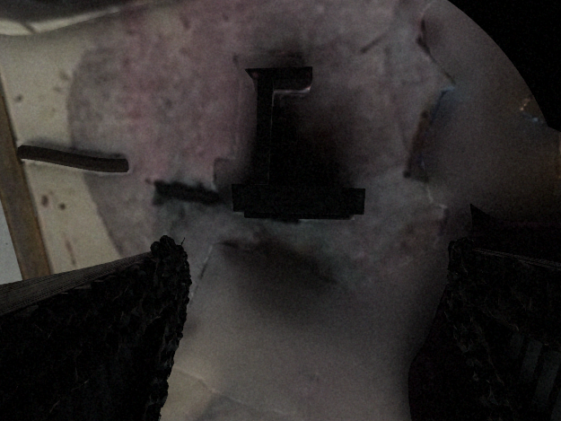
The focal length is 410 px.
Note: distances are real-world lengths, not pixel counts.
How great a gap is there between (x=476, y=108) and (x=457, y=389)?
10.9 centimetres

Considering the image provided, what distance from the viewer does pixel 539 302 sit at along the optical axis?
0.069m

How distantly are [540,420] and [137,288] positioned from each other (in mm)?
77

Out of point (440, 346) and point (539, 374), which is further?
point (440, 346)

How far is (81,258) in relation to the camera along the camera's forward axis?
0.519 ft

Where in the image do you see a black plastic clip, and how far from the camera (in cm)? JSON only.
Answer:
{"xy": [284, 200], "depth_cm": 13.9}

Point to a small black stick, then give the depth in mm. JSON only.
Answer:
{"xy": [84, 161], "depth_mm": 151}

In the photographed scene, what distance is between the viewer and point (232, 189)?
13.9 centimetres

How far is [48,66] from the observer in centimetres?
15.4

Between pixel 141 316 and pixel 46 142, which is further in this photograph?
pixel 46 142

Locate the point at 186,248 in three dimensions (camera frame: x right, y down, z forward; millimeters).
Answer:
(-37, 15, 158)

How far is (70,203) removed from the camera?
0.157 m

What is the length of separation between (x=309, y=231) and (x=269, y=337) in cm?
4.5

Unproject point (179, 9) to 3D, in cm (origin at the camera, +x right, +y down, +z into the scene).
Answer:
(-3.8, -7.6, 15.3)

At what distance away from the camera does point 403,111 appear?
0.509 ft

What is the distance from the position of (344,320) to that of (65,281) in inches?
4.75

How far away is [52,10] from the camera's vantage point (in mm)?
133

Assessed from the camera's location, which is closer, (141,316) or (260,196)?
(141,316)

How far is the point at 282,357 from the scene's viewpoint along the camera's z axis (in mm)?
160
